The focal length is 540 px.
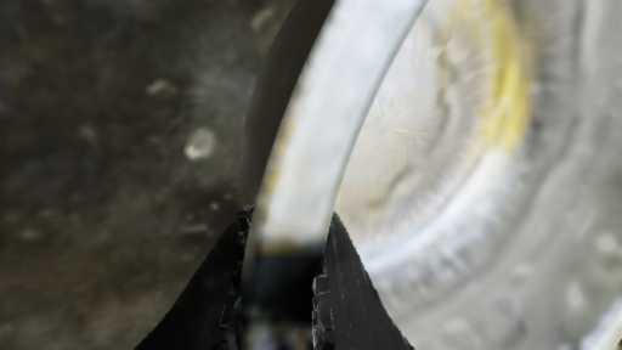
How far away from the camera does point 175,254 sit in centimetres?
19.1

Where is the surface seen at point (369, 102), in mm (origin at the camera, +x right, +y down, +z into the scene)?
(8, -10, 72)

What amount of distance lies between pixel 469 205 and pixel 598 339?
5.9 centimetres

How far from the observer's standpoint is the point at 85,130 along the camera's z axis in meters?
0.154

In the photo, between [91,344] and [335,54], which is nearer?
[335,54]

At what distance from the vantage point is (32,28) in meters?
0.135

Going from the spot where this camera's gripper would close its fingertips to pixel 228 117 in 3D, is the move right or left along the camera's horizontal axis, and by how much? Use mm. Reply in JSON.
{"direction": "left", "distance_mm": 23}

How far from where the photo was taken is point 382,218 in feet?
0.596

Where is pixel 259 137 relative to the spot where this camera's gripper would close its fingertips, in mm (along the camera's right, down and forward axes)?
(-6, -18, 5)

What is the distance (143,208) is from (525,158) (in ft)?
0.444

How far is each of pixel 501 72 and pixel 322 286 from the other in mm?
140

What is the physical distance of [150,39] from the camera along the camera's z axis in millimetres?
153

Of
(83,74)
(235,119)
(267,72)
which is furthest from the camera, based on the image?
(235,119)

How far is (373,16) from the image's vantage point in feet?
0.214

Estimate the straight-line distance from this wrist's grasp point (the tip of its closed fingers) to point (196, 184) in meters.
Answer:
0.089

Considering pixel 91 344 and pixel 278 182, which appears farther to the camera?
pixel 91 344

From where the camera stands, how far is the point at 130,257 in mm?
181

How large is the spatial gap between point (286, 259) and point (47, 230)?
116mm

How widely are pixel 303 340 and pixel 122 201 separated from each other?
0.107 meters

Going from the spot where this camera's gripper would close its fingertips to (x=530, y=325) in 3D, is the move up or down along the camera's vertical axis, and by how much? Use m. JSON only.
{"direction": "down", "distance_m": 0.039}

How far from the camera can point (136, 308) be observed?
0.191 meters

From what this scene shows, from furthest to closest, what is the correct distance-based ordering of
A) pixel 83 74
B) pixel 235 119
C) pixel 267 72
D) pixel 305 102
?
pixel 235 119 > pixel 83 74 > pixel 267 72 > pixel 305 102

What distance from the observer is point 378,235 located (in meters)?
0.183

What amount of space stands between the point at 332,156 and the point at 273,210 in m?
0.011

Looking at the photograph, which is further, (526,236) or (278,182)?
(526,236)

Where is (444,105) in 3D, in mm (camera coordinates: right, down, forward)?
(44, -23, 178)

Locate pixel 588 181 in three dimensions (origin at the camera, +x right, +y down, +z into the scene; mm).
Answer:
(95, 2, 184)
